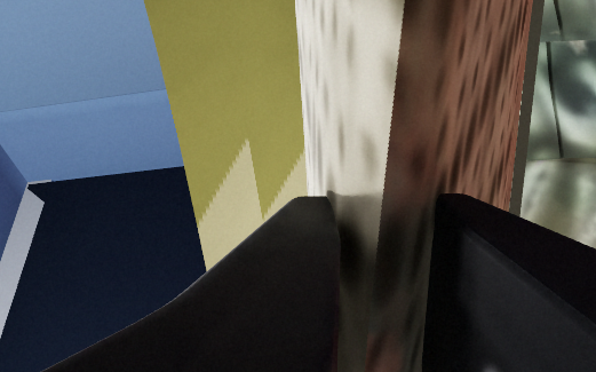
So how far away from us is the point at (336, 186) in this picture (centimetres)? The point at (336, 186) lies at roughly 6.5 cm from the camera.
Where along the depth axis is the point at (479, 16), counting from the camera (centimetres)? In this image, the depth of the point at (479, 16) is roughly 7.6 cm.
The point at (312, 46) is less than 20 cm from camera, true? yes
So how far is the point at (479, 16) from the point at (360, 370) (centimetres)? The point at (479, 16) and the point at (360, 370) are 3.0 cm apart.
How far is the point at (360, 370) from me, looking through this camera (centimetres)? From the viewpoint of this photo, the point at (360, 370) is 6.2 cm away.
